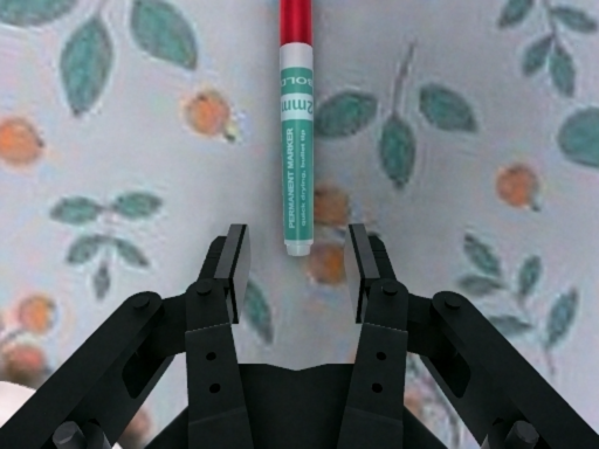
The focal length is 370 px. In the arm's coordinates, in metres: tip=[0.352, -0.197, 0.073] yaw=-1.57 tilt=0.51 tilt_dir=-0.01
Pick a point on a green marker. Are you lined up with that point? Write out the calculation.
Green marker: at (300, 126)
Where the gripper would land: (297, 242)
Offset right in the image ~ 0.001 m
Offset up in the image ~ 0.055 m
Image right, in the arm's axes = (cos(yaw), sin(yaw)) = (cos(-1.57), sin(-1.57)) = (0.001, -1.000)
Image up, in the arm's axes = (-sin(yaw), cos(yaw)) = (1.000, 0.001)
Move = offset right * image right + offset up * image up = 0.001 * (0.001, -1.000) + 0.055 * (1.000, 0.001) = (0.055, -0.001) m
Target = tip + move = (0.352, -0.197) + (0.055, -0.001) = (0.407, -0.198) m
Distance to move = sqrt(0.055**2 + (-0.001)**2) = 0.055 m
Lined up (within 0.02 m)? 0.055 >= 0.02, so no
